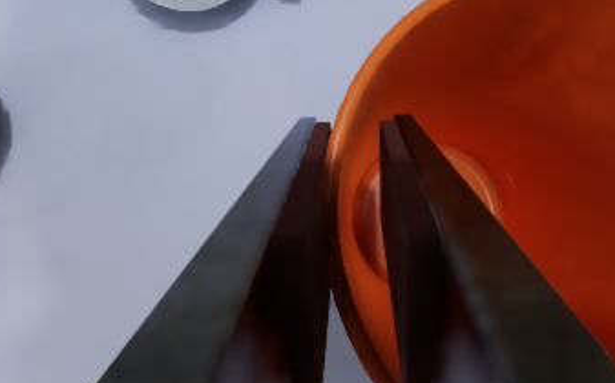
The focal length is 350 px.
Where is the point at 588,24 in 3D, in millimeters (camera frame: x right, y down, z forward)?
(56, -33, 59)

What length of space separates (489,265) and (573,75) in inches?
3.01

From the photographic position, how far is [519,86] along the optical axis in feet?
0.284

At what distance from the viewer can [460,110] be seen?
0.359 ft

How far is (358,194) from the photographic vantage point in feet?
0.487

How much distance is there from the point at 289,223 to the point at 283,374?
0.016 meters

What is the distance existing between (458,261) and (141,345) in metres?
0.022

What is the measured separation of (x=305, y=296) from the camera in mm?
37

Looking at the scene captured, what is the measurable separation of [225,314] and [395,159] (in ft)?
0.105

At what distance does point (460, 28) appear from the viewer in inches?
2.44

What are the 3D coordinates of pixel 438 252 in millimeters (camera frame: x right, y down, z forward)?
(13, 6, 33)

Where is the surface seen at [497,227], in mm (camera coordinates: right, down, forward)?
(18, 3, 30)

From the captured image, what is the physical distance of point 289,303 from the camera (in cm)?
3.7

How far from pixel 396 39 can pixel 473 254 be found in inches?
1.46

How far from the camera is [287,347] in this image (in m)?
0.040

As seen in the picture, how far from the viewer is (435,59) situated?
7.2cm

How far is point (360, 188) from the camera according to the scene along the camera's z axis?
0.487 feet

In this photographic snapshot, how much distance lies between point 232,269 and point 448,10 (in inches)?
2.07
